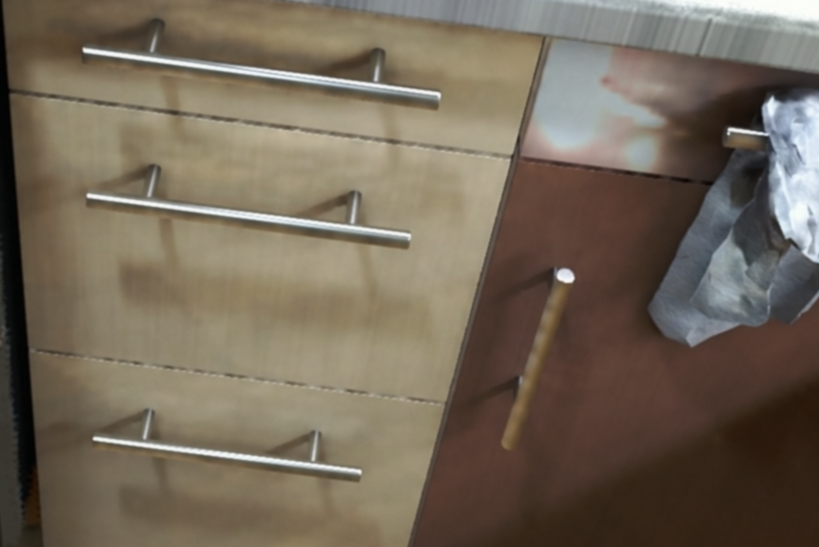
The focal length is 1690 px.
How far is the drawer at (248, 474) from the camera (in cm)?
134.5
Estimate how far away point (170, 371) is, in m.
1.25
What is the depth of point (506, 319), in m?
1.16
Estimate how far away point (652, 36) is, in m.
0.91
